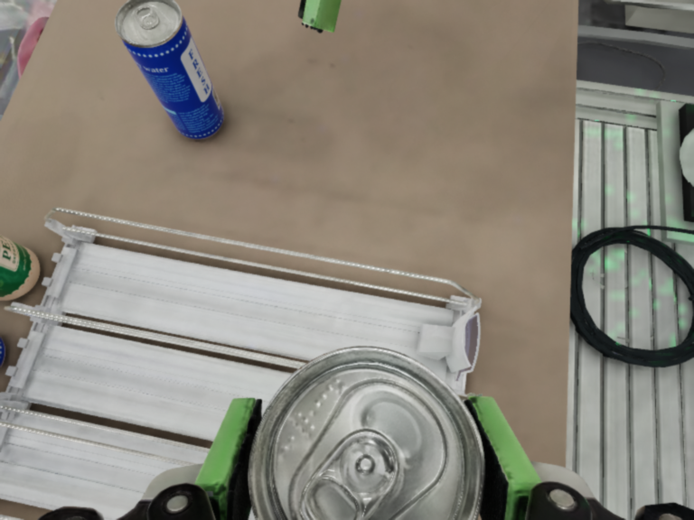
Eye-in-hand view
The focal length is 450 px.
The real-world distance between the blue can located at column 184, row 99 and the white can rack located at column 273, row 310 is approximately 203 mm.
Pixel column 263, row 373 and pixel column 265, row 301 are 63 mm apart.
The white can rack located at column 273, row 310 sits 404 mm from the camera.
